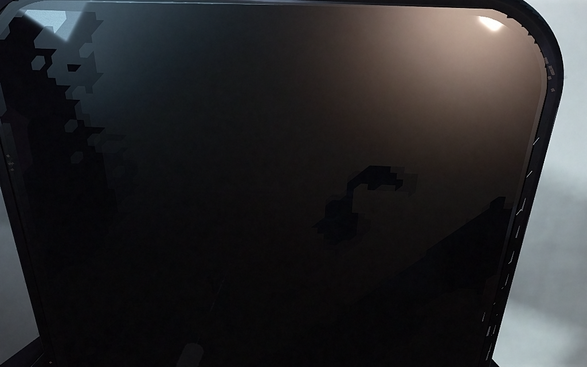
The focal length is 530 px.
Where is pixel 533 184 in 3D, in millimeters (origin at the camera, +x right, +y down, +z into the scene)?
(34, 0, 76)

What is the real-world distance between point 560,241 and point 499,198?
0.494 feet

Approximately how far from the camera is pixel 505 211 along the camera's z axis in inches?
3.10

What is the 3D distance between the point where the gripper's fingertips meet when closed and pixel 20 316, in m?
0.136

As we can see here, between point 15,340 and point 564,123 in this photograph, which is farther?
point 15,340

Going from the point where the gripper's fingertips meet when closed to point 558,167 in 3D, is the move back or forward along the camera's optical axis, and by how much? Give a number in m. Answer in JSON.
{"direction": "forward", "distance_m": 0.083}

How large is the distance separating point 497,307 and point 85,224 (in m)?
0.067

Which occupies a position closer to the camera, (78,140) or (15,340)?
(78,140)

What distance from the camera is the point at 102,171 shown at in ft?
0.262

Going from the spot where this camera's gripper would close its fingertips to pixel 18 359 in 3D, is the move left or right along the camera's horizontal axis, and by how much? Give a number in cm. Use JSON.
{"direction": "left", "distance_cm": 4.4}

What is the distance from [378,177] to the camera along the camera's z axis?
78 millimetres

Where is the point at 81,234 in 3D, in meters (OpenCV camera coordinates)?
(-0.034, 0.008, 0.086)

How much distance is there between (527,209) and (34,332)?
19.4 cm

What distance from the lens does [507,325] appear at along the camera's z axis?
228 millimetres

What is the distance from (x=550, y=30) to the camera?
0.067 m

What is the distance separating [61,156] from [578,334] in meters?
0.228

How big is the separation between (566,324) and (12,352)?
228mm

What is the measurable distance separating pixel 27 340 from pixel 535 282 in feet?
0.667

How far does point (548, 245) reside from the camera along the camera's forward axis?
209mm

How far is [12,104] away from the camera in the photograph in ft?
0.249

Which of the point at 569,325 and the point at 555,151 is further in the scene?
the point at 569,325

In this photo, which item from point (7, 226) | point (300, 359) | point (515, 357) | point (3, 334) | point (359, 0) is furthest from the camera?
point (515, 357)

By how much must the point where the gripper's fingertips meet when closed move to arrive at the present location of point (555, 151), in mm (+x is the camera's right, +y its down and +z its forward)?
(99, -48, 80)

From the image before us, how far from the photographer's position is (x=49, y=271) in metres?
0.090

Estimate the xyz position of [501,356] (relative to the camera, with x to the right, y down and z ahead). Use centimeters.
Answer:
(9.2, 7.7, 23.7)

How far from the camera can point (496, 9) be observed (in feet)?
0.215

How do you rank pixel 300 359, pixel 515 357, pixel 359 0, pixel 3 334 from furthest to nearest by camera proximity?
pixel 515 357
pixel 3 334
pixel 300 359
pixel 359 0
